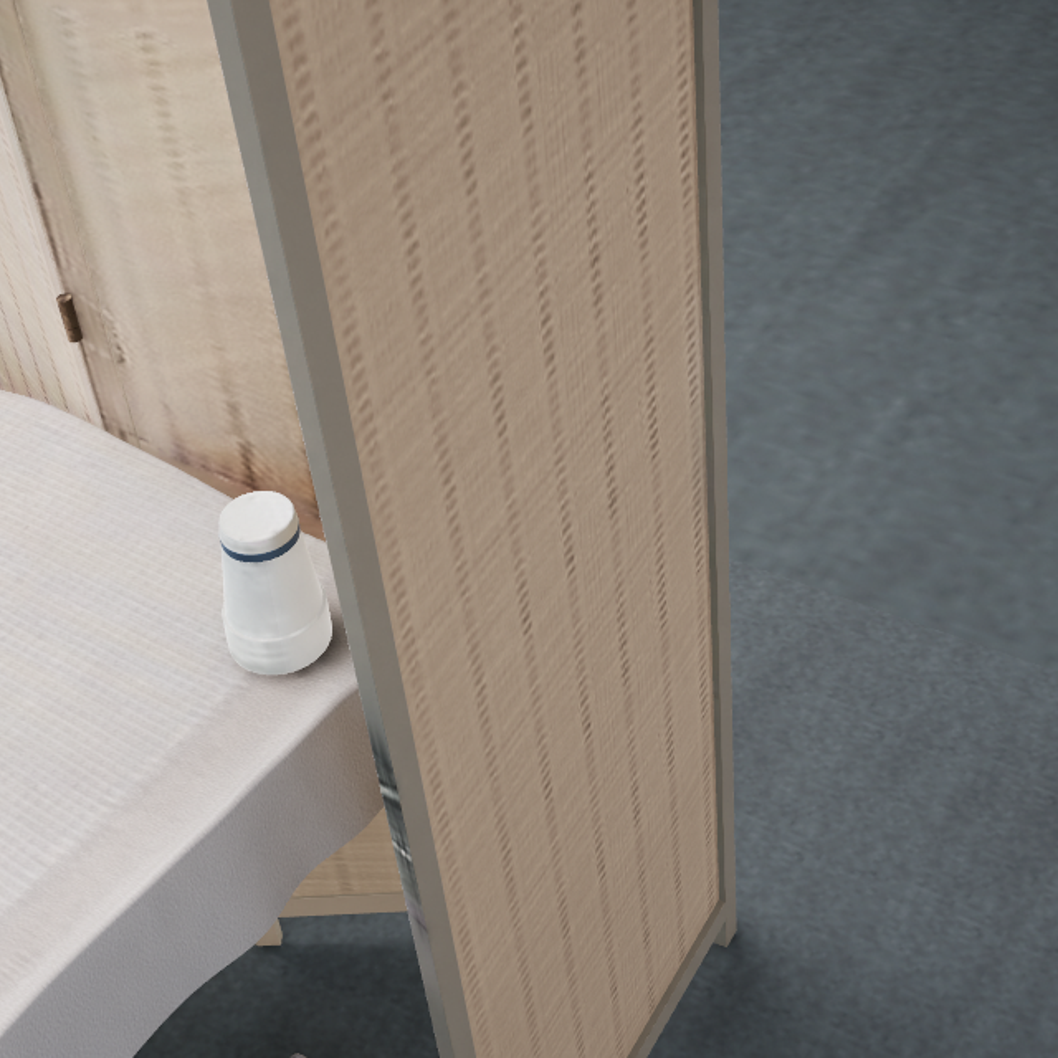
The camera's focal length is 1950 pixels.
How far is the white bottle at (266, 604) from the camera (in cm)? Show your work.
Real span: about 7.4 cm
Opposite edges: (221, 614), (325, 592)
Apparent span = sqrt((325 - 221)^2 + (614 - 592)^2) = 106 px
Distance = focal length * real span / apparent span = 1950 * 7.4 / 106 = 136.1 cm
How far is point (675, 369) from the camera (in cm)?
146.3
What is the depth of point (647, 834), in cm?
170.7
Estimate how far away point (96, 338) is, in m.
1.57
